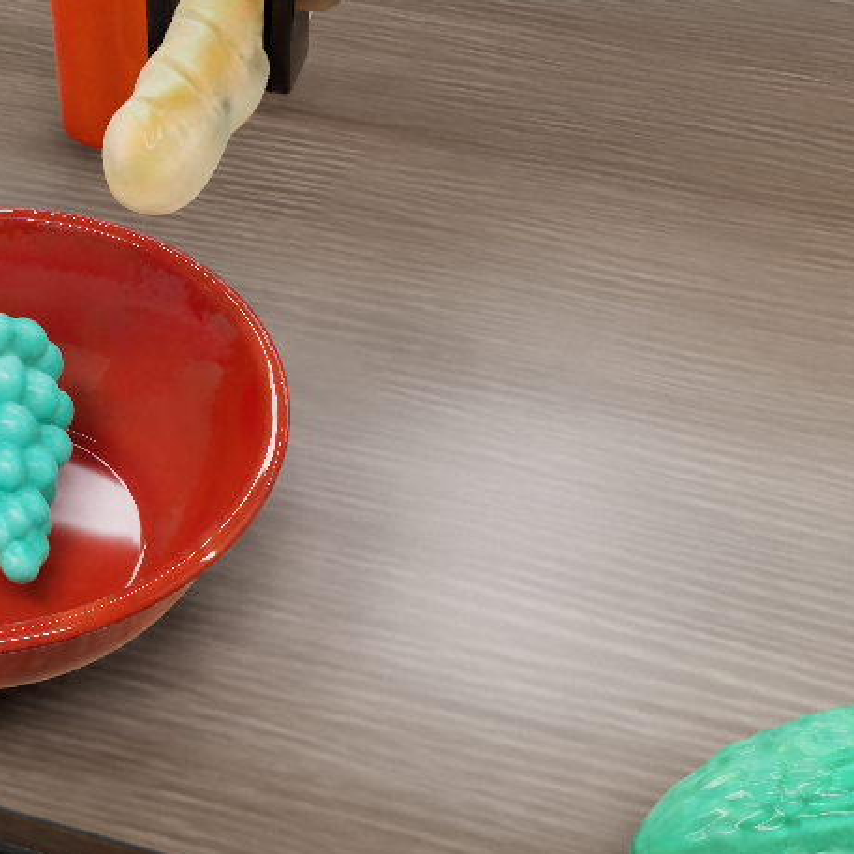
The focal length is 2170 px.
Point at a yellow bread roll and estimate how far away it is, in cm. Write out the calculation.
Location: (184, 100)
Edge pixels: (151, 57), (250, 114)
Span in pixels = sqrt((250 - 151)^2 + (114 - 57)^2) = 114 px
Real span ≈ 2.9 cm
Depth = focal length * real span / span in pixels = 2170 * 2.9 / 114 = 55.2 cm
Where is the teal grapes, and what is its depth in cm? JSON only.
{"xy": [25, 420], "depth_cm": 56.4}
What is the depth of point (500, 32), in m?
0.762
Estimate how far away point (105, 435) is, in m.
0.601
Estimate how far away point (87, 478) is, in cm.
59.2
